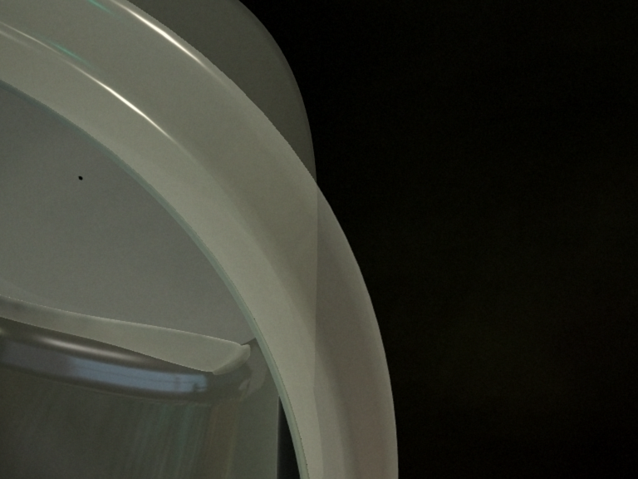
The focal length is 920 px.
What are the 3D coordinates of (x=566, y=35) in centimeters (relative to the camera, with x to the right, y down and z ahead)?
(5.0, -4.1, 18.6)

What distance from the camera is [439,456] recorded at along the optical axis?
0.26 m

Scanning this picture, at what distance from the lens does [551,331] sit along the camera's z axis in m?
0.23

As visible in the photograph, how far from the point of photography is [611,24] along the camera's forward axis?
182 millimetres

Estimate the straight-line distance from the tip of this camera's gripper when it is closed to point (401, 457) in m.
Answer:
0.13

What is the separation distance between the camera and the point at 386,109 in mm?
204

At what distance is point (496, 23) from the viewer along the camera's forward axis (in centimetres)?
18.7

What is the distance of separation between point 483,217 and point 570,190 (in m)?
0.02

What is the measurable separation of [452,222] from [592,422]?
0.07m

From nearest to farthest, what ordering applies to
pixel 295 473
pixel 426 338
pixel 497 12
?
pixel 295 473
pixel 497 12
pixel 426 338

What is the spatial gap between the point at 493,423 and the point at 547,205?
0.232 ft

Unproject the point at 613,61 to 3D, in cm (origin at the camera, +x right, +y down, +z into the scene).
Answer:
(5.9, -3.6, 18.6)

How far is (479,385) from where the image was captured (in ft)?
0.80

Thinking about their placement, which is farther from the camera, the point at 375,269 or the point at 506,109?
the point at 375,269

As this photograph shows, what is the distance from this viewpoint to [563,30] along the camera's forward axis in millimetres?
185

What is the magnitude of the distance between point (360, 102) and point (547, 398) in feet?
0.31

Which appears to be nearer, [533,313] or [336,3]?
[336,3]

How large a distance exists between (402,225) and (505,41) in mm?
52

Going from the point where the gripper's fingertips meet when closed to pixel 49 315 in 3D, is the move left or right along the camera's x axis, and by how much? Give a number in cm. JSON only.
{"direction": "left", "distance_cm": 5.5}

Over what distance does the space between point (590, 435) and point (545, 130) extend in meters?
0.09

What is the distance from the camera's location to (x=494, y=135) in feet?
0.66

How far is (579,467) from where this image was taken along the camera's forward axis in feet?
0.82

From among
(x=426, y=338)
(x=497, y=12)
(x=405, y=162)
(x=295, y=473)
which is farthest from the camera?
(x=426, y=338)

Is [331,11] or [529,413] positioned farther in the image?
[529,413]

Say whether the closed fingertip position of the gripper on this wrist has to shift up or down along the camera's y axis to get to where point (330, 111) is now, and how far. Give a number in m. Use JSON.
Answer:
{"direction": "up", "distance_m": 0.058}

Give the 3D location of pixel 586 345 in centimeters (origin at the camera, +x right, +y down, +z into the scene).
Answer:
(6.6, 2.6, 22.8)

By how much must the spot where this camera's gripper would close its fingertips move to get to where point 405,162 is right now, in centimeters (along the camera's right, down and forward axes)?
(1.9, -4.6, 6.9)
